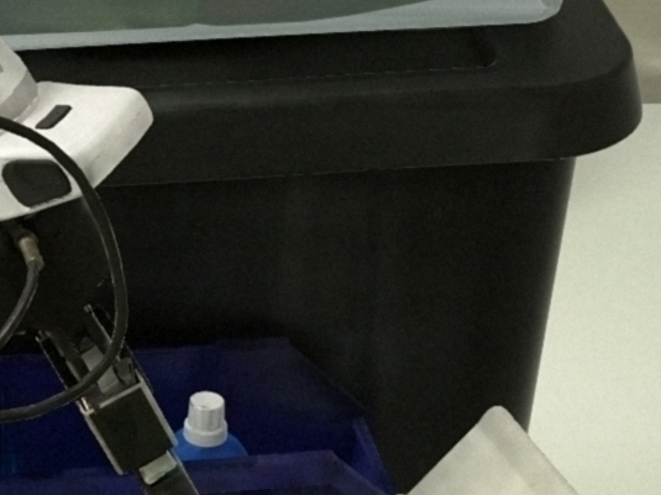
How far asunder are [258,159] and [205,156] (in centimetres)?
3.0

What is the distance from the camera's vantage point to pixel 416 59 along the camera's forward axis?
1.564 meters

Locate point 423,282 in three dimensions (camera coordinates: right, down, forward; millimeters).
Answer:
(54, 20, 1602)

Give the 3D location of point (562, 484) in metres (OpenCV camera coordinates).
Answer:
(0.112, 0.114, 1.320)

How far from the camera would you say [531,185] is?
62.28 inches

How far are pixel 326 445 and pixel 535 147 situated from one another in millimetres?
226

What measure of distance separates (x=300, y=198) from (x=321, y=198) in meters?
0.012

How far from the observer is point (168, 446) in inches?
51.34

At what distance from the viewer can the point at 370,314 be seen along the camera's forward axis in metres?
1.612

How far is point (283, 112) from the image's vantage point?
149.9 centimetres

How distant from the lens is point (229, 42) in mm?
1579

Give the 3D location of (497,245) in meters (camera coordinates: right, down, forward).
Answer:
(0.097, -0.001, 1.597)

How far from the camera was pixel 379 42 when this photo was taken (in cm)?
158.4

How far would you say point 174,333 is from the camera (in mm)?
1599

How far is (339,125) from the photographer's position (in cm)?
150.7

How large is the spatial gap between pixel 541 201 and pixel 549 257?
4.8 cm
